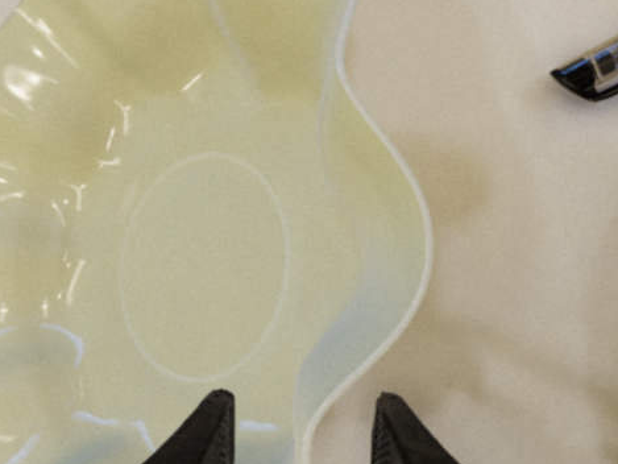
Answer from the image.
Query: What's the depth of the spot at pixel (398, 357) in this frame?
Result: About 0.148 m.
Query: Relative to the camera, is the spot at pixel (443, 102) nearer than the spot at pixel (585, 165)? True or false?
Result: False.
Query: How far is the spot at pixel (402, 29) from where the picture was taken?
Result: About 0.167 m.
Query: I want to know how far the spot at pixel (560, 23) is from the camera.
Result: About 0.142 m.
Query: Is the spot at pixel (567, 158) less than 0.09 m out from the lens? True or false?
Result: False.
Query: Please tell me the depth of the spot at pixel (447, 256) as seen from the camera.
Result: About 0.146 m.
